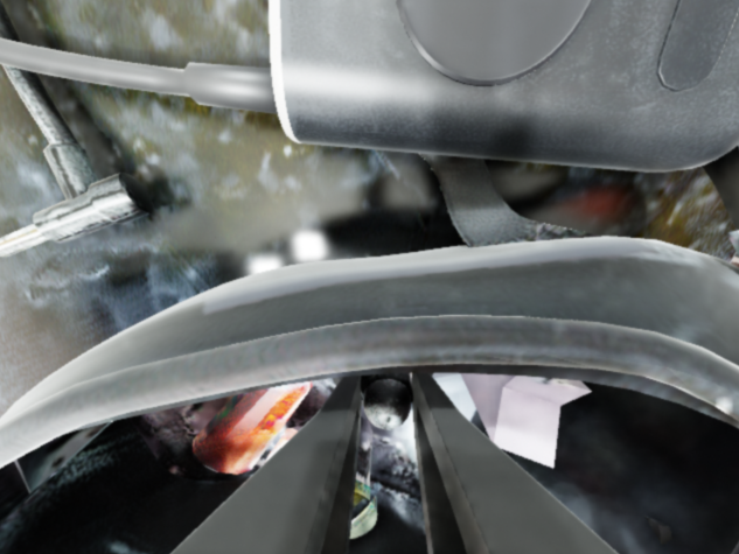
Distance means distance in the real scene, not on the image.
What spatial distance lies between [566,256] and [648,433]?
0.102 meters

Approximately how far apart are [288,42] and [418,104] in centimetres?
3.6

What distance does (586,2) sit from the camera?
6.7cm

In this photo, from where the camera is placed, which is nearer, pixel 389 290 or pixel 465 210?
pixel 389 290

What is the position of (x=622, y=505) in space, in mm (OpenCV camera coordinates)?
(96, 86, 107)

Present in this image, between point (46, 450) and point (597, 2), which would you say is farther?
point (46, 450)

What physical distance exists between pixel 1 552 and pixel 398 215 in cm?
15.6

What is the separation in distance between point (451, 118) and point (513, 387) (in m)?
0.088

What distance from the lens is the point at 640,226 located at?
12.9 cm

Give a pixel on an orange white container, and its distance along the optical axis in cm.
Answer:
[259, 427], 12.7 cm

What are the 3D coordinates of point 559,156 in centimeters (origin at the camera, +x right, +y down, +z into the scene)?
(6.0, -3.8, 9.0)

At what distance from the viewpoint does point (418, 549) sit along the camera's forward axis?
0.119 metres

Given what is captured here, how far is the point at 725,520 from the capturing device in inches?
3.33

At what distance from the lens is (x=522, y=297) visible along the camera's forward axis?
57mm

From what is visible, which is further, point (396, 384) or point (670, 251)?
point (396, 384)

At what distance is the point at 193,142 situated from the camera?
0.118 meters

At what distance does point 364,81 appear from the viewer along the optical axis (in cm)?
7.3

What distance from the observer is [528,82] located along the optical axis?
73 mm
